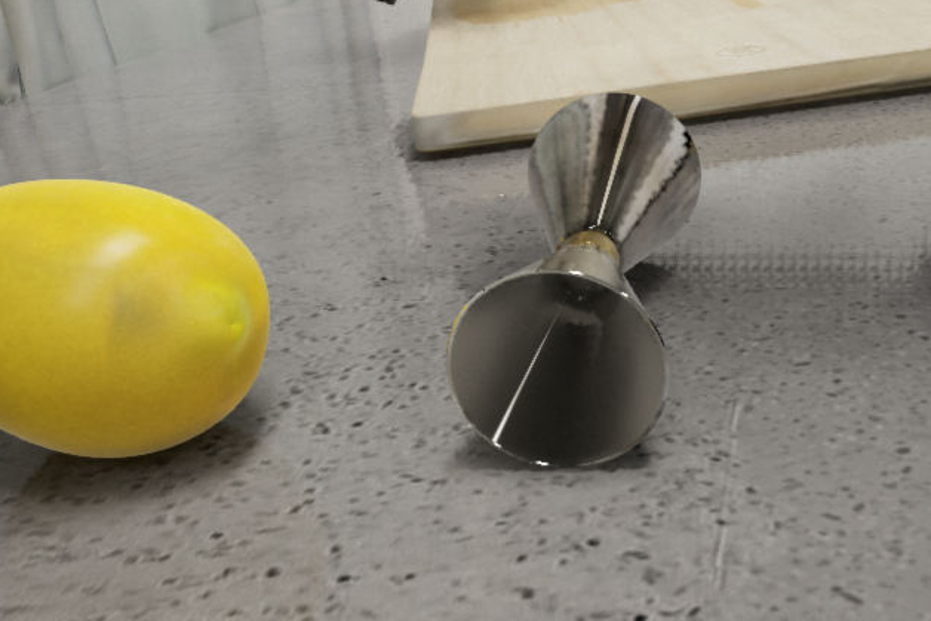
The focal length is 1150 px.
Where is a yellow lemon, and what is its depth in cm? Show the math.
Pixel: (73, 271)
Opposite edges: (91, 181), (91, 456)
Size in the image = 456 - 181 = 275 px
Physical size ≈ 5.5 cm
Depth = focal length * physical size / size in the image = 1150 * 5.5 / 275 = 23.0 cm
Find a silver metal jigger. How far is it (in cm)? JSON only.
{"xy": [558, 332], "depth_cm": 24.6}
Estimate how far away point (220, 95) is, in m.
0.646
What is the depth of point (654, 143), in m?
0.288
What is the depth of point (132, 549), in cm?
21.4
